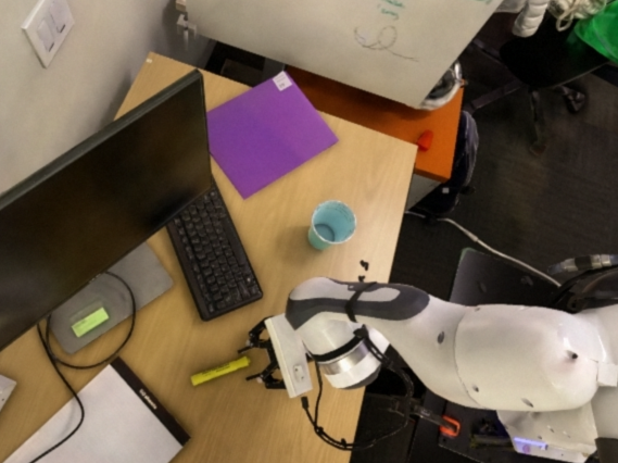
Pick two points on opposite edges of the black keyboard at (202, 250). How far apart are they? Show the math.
Actual size ≈ 14.2 cm
Endpoints: (178, 261), (238, 235)
Size in the image = √((238 − 178)² + (261 − 235)²) = 65 px
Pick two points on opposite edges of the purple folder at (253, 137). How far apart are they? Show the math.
Actual size ≈ 28.7 cm
Endpoints: (216, 161), (310, 103)
Size in the image = √((310 − 216)² + (161 − 103)²) = 110 px
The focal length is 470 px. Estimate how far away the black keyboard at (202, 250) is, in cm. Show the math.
Distance = focal length × actual size ÷ size in the image = 470 × 14.2 ÷ 65 = 102.7 cm
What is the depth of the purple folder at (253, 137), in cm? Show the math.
Distance = focal length × actual size ÷ size in the image = 470 × 28.7 ÷ 110 = 122.6 cm
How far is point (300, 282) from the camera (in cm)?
104.3
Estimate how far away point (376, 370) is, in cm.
70.5
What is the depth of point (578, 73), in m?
1.805
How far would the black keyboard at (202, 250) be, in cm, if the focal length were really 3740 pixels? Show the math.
Distance = focal length × actual size ÷ size in the image = 3740 × 14.2 ÷ 65 = 817.0 cm
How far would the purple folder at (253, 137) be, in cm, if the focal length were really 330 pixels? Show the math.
Distance = focal length × actual size ÷ size in the image = 330 × 28.7 ÷ 110 = 86.1 cm
